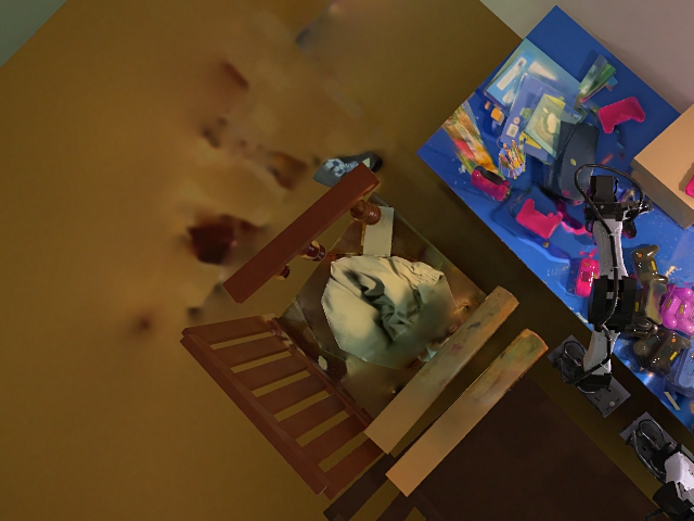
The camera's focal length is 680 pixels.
The range from the camera to point <643, 357> is 1.8m.
The range from the camera to the beige cloth seen at <365, 306> is 2.2m.
The range from the camera to point <672, 318> is 1.8m.
The range from the camera to point <380, 266> is 2.2m.
The range from the camera to point <621, 267> is 1.5m.
The range from the camera to point <588, 80> is 2.0m.
The distance between the lens and point <693, 189> is 1.7m.
The z-distance from the camera to point <339, 161> is 2.6m.
